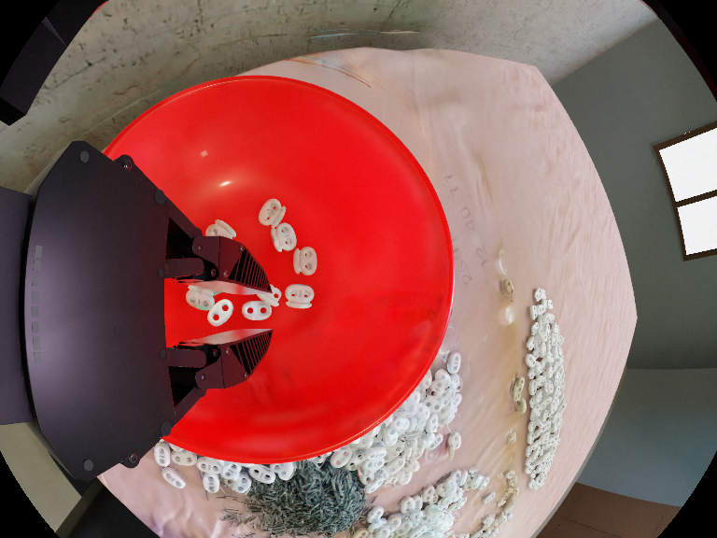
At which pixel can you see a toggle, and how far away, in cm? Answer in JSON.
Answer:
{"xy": [281, 237], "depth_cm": 21.4}

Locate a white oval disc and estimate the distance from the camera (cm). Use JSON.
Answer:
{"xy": [254, 304], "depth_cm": 19.8}

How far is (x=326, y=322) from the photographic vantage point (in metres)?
0.220

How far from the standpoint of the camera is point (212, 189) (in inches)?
7.71

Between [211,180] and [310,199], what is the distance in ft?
0.281

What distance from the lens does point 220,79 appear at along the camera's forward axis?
0.477 feet

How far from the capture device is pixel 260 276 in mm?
164

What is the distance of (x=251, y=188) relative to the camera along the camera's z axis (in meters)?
0.212

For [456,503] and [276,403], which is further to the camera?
[456,503]

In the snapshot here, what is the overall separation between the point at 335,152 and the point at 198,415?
216 mm

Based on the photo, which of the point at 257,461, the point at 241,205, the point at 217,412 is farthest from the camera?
the point at 241,205

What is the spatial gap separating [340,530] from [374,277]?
25.3 cm

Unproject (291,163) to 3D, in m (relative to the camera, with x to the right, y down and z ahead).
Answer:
(-0.056, -0.088, 0.216)

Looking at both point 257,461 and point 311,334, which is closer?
point 257,461

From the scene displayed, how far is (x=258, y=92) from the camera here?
0.165 metres

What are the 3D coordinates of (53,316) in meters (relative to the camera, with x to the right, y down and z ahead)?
(-0.064, 0.010, 0.032)

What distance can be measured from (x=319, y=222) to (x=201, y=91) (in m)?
0.144

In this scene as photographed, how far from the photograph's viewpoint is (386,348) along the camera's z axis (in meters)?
0.196

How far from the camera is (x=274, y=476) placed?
177 mm
